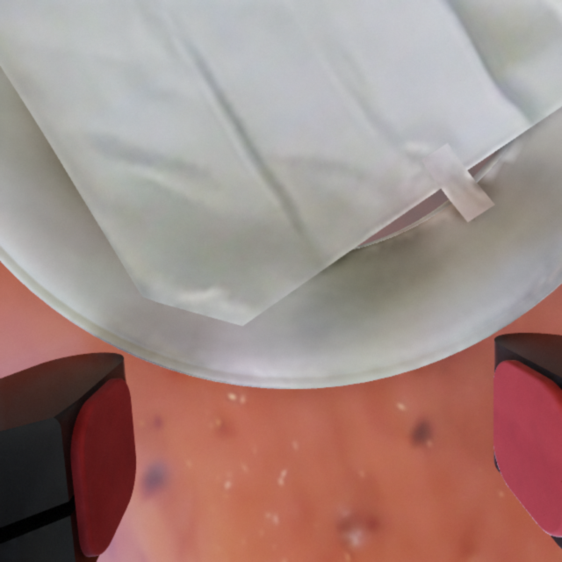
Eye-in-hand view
Is the gap between the camera and point 189,95 smaller than 4.8 centimeters? Format: JSON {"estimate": false}
Tell me the distance from the viewpoint to point 131,301. Use cm. Round it. Format: JSON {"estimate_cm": 10}
What's the distance from my viewpoint to point 493,227, in cm? Round it. Format: JSON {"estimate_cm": 10}
Depth reading at point 363,252, in cm? Round it. Format: JSON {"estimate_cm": 10}
Could you work out the distance between point 189,95 and point 212,335, in cm? Round it. Format: JSON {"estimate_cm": 7}
How far is point 92,61 from where the picture was taken, in cm? Round it. Format: JSON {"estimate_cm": 10}
